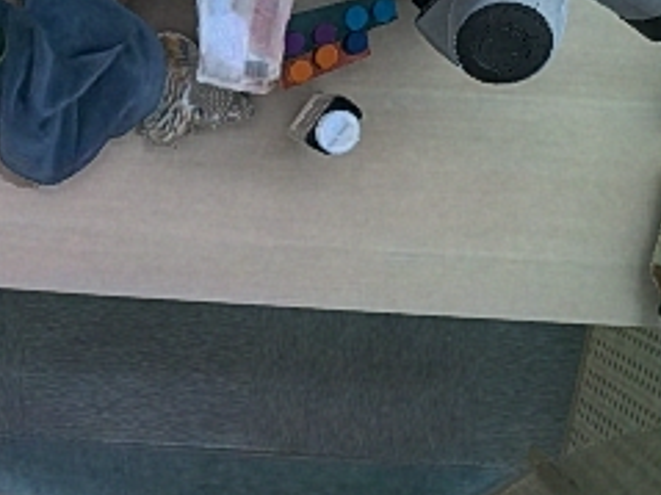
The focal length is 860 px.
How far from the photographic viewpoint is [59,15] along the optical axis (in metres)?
0.880

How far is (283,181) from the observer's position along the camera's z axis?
1074 millimetres

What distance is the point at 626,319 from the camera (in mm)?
1193

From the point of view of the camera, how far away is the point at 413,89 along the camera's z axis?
1084 millimetres

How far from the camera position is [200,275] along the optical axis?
1075 millimetres

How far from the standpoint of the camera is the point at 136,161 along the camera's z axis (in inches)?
40.67
